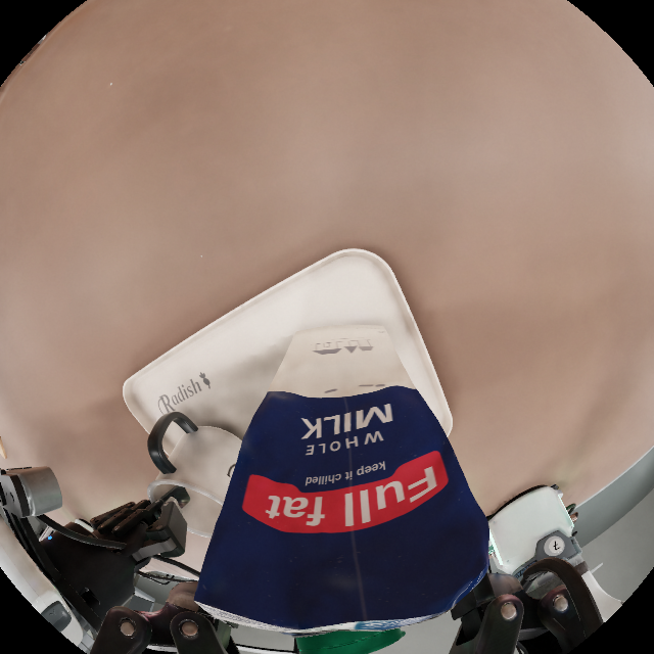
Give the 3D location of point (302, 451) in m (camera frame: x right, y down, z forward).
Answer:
(-0.008, 0.043, 0.091)

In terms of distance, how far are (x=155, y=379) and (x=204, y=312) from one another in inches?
3.96

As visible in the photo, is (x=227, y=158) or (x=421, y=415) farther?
(x=227, y=158)

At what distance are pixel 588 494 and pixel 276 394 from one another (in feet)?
2.543

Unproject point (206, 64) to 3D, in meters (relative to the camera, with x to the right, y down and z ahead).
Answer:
(-0.105, -0.230, 0.152)

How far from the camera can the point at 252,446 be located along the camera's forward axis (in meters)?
0.089

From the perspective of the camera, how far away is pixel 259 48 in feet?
0.487

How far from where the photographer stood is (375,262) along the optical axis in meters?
0.205

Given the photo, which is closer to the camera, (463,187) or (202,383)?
(463,187)

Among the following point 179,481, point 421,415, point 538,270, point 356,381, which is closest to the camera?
point 421,415

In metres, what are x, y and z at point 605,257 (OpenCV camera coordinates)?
(0.320, -0.080, 0.200)

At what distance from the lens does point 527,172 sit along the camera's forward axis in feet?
0.590

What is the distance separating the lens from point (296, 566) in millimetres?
49

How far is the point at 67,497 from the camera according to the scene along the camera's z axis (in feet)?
1.290

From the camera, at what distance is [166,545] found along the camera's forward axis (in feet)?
0.442

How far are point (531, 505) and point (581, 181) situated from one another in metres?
0.451

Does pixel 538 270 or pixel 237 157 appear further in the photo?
pixel 538 270

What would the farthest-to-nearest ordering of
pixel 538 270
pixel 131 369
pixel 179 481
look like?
pixel 131 369 > pixel 538 270 > pixel 179 481

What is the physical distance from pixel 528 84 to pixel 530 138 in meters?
0.066

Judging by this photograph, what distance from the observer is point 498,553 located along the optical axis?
279mm

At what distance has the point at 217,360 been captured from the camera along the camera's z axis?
0.240 m

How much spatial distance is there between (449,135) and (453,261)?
10.8cm

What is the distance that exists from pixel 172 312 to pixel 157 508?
0.602 feet
